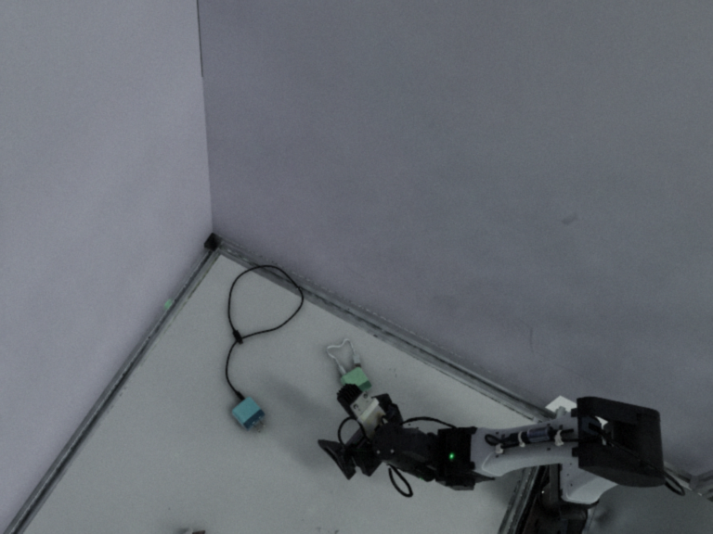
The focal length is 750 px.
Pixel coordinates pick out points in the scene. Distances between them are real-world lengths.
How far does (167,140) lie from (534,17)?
56.8 cm

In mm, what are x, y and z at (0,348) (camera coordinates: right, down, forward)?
(-439, 100, 919)

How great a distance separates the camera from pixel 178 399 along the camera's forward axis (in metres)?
1.339

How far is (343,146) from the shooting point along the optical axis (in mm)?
1085

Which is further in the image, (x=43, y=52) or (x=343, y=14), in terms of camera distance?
(x=343, y=14)

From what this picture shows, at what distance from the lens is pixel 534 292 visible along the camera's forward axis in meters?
1.169

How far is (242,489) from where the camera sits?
1.284 metres

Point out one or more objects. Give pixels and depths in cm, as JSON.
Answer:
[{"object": "blue plug", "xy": [252, 415], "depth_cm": 131.7}]

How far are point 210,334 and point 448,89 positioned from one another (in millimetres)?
722

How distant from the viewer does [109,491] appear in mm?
1253

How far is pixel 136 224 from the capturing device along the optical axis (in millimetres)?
1131

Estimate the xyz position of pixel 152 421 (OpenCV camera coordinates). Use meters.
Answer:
(-0.360, 0.273, 1.315)

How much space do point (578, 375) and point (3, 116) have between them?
1007mm

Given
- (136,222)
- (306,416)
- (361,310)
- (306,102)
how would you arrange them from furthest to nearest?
(361,310)
(306,416)
(136,222)
(306,102)

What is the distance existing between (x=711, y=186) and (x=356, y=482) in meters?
0.781

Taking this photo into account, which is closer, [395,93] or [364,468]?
[395,93]

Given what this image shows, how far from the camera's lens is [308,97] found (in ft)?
3.374

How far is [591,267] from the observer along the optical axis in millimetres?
1052
